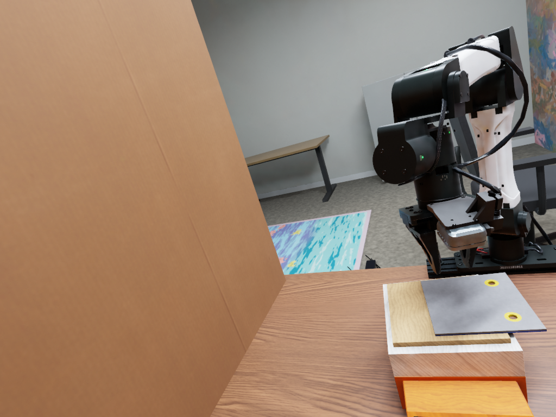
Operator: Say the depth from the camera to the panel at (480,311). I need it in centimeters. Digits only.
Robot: 42.1
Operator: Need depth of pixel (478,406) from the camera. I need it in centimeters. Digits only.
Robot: 36.6
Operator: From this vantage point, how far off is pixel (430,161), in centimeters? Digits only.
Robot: 36.7
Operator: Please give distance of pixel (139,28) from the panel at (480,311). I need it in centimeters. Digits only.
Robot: 72.2
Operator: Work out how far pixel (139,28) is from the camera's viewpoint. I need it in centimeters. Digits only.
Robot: 54.5
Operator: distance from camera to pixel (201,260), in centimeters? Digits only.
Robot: 59.9
